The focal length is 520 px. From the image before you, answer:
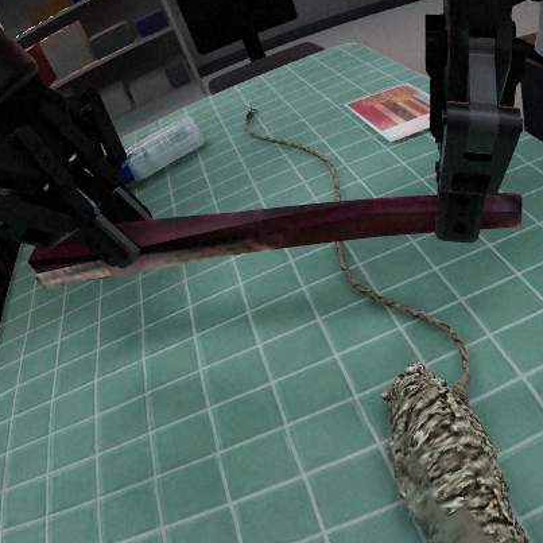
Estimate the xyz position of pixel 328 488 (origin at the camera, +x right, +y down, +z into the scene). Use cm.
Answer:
(3.1, 11.9, 26.7)

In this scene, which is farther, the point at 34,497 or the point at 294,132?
the point at 294,132

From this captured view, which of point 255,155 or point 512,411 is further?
point 255,155

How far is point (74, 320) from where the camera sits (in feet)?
1.58

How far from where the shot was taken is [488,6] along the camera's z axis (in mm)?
147

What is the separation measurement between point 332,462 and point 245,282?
19.1cm

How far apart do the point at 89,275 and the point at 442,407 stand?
0.24 meters

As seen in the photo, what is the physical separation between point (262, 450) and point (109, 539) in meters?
0.12

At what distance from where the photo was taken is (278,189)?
0.53 metres

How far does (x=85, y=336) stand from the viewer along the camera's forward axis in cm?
45.5

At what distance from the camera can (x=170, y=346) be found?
0.40m

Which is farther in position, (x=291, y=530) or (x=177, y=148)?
(x=177, y=148)

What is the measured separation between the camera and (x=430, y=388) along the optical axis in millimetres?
238

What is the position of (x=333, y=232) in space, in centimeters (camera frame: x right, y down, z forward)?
(3.3, -2.1, 27.6)

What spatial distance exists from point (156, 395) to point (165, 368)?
0.084 ft

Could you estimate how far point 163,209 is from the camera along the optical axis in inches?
23.17

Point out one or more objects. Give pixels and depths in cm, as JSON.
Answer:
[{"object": "long dark red bar", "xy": [54, 268], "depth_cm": 34.2}]

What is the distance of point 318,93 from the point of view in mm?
705
